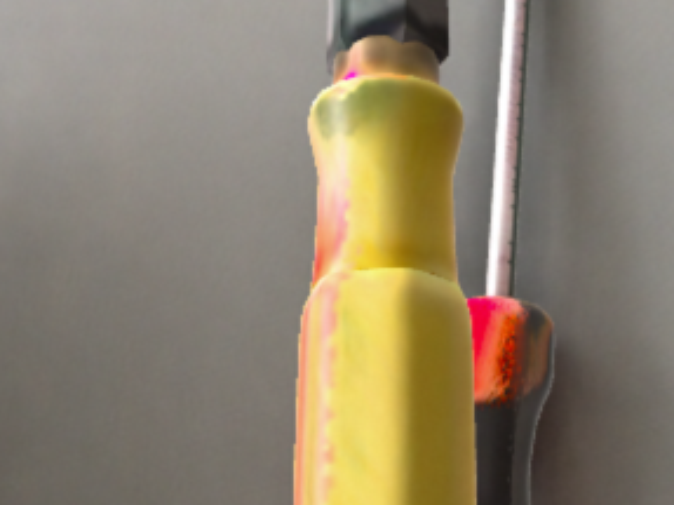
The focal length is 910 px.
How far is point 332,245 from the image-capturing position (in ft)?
0.343

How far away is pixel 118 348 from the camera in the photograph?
20.8cm

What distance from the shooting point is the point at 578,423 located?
0.595 ft

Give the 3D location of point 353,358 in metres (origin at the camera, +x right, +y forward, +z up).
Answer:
(0.002, 0.097, -0.011)

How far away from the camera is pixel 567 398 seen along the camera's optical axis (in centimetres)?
18.3

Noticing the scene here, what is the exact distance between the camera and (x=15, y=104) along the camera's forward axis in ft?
0.764

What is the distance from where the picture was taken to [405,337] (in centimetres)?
9.6

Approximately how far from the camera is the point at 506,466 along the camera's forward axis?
0.163 meters

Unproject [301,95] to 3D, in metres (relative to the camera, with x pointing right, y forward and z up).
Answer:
(-0.008, 0.216, 0.037)

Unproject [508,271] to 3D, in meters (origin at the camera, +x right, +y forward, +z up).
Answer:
(0.035, 0.181, -0.004)

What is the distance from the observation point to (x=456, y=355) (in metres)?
0.100

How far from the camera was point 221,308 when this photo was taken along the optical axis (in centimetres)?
20.5
